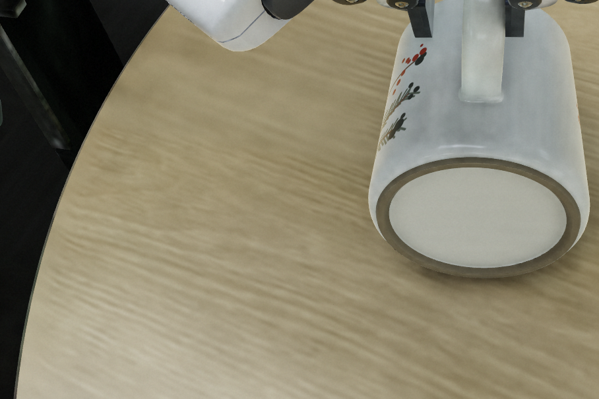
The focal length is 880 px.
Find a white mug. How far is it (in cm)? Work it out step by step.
Location: (459, 117)
Endpoints: (385, 103), (582, 143)
Apparent size = √((582 − 385)² + (143 − 103)²) = 201 px
Real size ≈ 9.0 cm
Depth = focal length × real size ÷ apparent size = 880 × 9.0 ÷ 201 = 39.4 cm
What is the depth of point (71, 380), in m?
0.43
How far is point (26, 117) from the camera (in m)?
1.57
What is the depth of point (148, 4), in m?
1.70
